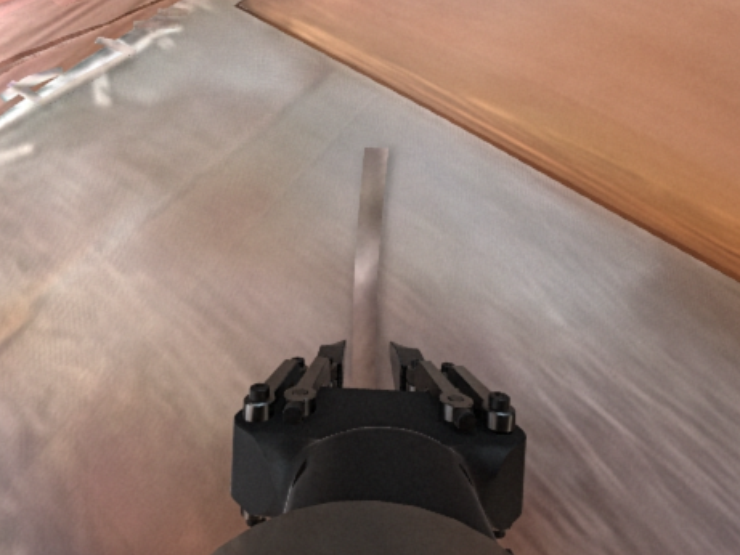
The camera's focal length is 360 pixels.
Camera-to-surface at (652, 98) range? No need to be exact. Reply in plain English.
32 cm or so.
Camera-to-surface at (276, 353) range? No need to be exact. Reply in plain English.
25 cm or so.
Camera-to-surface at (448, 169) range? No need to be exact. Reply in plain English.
29 cm or so.
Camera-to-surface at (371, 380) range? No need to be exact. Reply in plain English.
24 cm or so.
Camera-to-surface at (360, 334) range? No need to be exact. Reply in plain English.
25 cm or so.
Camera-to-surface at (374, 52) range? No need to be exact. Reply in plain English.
33 cm or so.
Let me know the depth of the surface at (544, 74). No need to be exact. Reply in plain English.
32 cm from the camera.
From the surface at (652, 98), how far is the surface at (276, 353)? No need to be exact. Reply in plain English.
approx 38 cm
